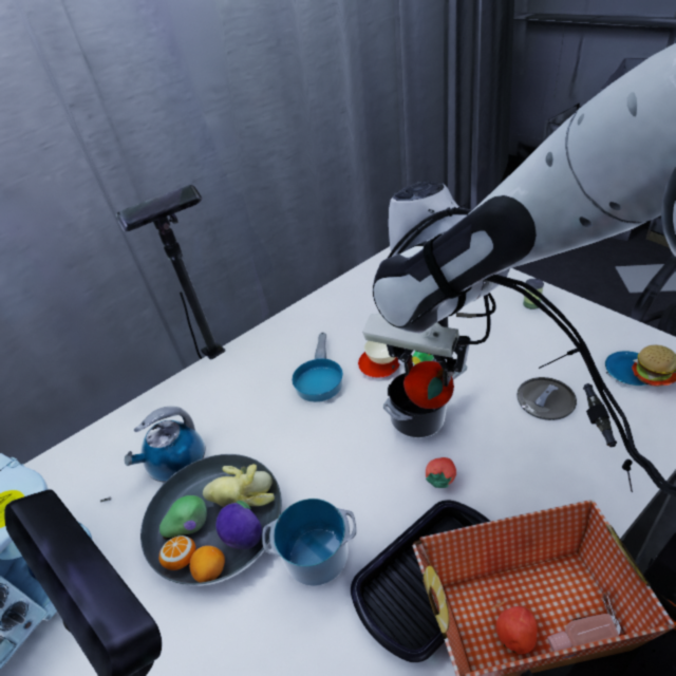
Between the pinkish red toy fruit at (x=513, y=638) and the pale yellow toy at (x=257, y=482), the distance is 47.0 cm.
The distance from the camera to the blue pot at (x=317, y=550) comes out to 87.8 cm.
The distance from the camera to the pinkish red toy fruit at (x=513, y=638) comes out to 67.2 cm.
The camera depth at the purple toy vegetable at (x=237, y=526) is 86.6 cm.
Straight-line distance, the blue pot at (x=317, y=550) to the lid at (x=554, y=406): 53.2 cm.
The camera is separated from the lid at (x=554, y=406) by 102.9 cm.
